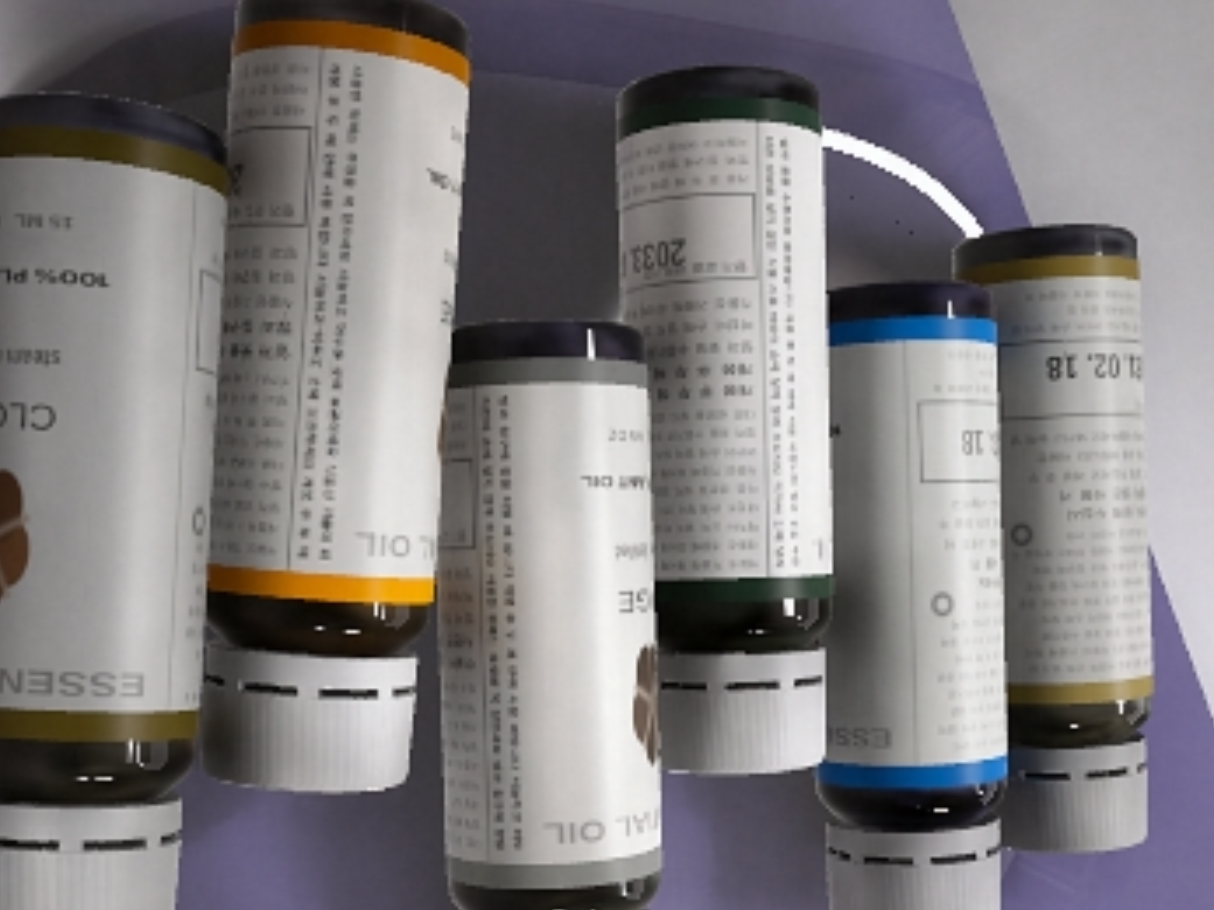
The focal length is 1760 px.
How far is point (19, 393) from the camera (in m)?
0.158
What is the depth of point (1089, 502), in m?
0.216
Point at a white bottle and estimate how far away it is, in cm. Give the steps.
Pixel: (561, 859)
Edge pixels: (438, 629), (653, 623)
Span in the image = √((653 − 438)² + (629 − 623)²) = 215 px
Actual span ≈ 2.3 cm
Distance from the camera = focal length × actual span ÷ span in the image = 1760 × 2.3 ÷ 215 = 18.8 cm
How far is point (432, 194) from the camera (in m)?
0.173
